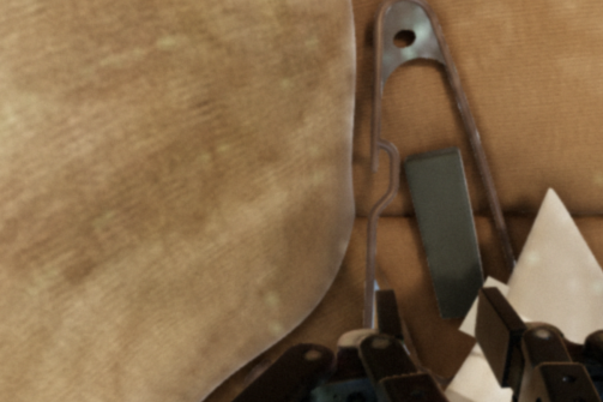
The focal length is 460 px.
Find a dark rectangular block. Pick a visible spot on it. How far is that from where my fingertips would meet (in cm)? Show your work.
Where the fingertips would meet: pixel (435, 312), depth: about 16.7 cm
Dark rectangular block: pixel (439, 180), depth: about 32.9 cm
Ahead = object depth - fingertip depth = 32.9 - 16.7 = 16.2 cm
Right of the fingertips: about 3.2 cm
Down from the fingertips: about -6.0 cm
Distance = sqrt(ahead^2 + right^2 + down^2) = sqrt(16.2^2 + 3.2^2 + (-6.0)^2) = 17.6 cm
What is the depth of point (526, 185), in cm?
33.5
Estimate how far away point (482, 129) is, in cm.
32.1
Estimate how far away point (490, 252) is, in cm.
36.3
